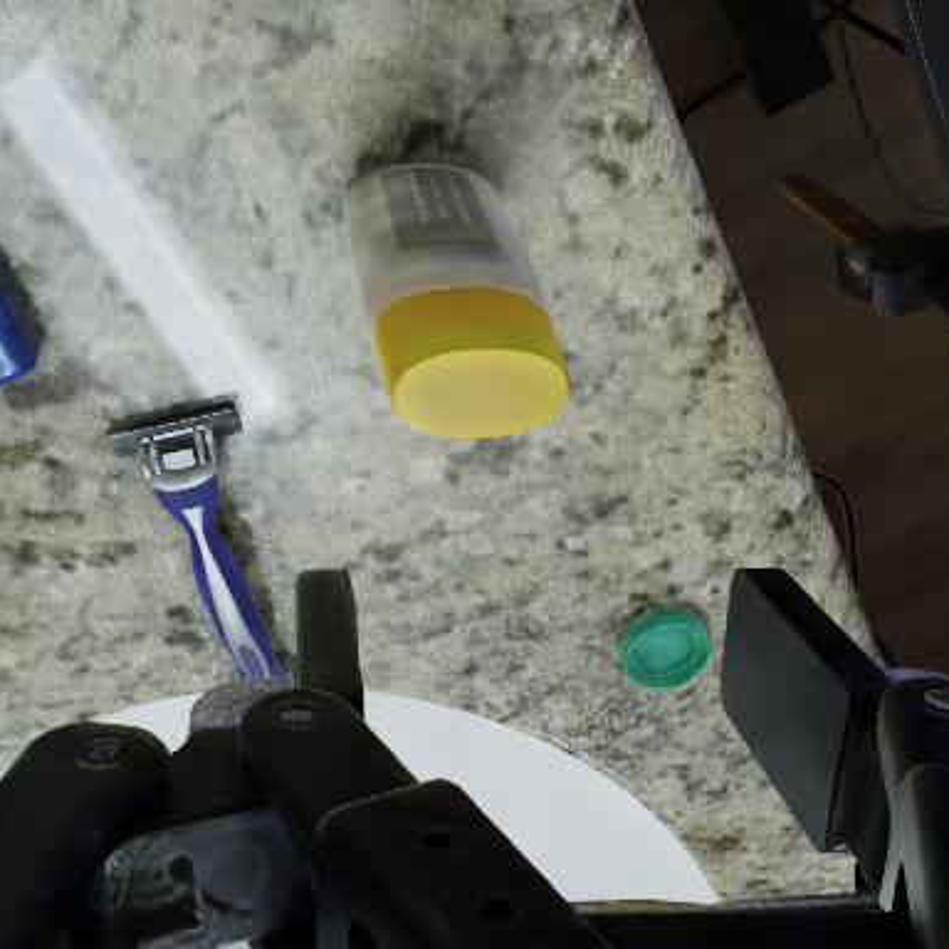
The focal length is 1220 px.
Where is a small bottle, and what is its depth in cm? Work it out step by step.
Pixel: (463, 221)
Edge pixels: (348, 259), (516, 231)
Size in pixels = √((516 - 348)² + (259 - 231)²) = 170 px
Real size ≈ 4.0 cm
Depth = focal length × real size / size in pixels = 1220 × 4.0 / 170 = 28.7 cm
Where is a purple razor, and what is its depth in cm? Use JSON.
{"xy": [211, 572], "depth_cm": 37.1}
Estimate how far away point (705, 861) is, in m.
0.496
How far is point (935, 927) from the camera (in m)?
0.087
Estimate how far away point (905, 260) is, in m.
0.546
